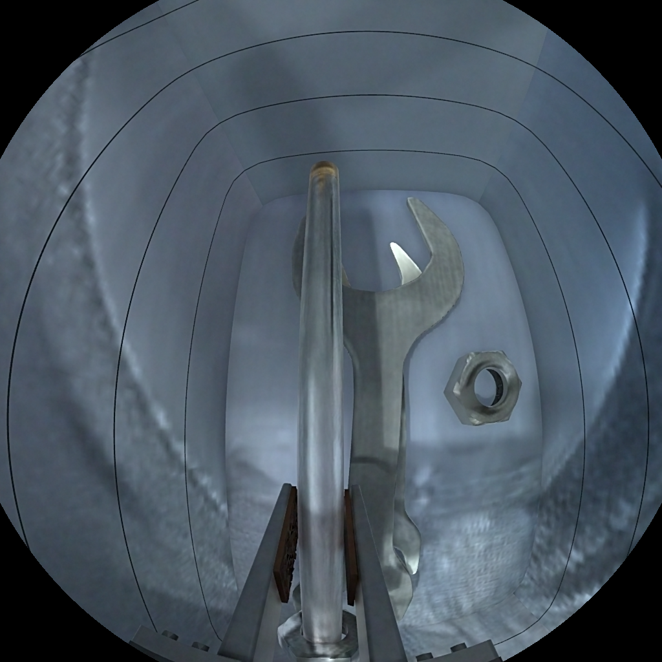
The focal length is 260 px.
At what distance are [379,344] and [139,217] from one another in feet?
0.52

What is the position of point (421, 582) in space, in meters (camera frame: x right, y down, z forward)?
(0.070, 0.194, 0.122)

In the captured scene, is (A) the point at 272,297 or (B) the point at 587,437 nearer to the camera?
(B) the point at 587,437

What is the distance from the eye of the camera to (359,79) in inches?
4.62

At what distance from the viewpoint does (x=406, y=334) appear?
0.16m

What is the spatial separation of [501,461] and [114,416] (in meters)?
0.24

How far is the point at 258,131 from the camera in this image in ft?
0.52

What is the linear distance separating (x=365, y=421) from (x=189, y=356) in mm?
116

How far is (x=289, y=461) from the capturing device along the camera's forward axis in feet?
0.54

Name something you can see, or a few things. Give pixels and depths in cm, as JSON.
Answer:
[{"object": "metal shaft", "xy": [324, 617], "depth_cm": 6.4}, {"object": "hex nut", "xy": [494, 414], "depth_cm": 12.9}, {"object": "large open-ended wrench", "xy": [370, 318], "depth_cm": 16.7}]

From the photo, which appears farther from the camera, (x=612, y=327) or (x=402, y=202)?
(x=402, y=202)

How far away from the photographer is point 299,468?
9.3 centimetres

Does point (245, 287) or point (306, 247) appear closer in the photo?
point (306, 247)

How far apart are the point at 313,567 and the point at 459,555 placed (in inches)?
5.42

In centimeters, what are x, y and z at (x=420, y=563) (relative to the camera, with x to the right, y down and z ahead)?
(6.7, 17.4, 12.8)

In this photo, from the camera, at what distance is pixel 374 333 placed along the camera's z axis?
16.4 centimetres

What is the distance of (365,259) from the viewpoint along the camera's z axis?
0.659ft

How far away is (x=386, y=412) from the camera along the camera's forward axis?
149 millimetres
